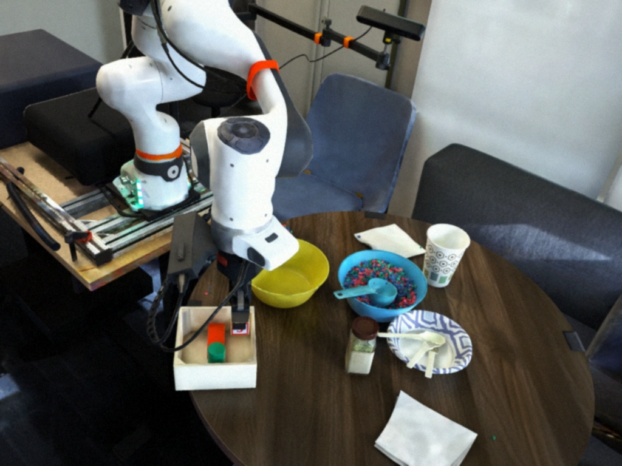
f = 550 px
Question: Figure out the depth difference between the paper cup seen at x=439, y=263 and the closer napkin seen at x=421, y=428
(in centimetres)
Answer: 24.6

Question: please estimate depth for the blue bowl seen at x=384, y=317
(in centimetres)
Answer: 104.0

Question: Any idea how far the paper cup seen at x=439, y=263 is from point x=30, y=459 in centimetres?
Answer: 158.6

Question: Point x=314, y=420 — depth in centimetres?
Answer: 88.6

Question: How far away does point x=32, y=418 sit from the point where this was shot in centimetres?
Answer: 198.5

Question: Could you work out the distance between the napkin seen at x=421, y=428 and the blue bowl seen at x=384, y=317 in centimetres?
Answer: 22.4

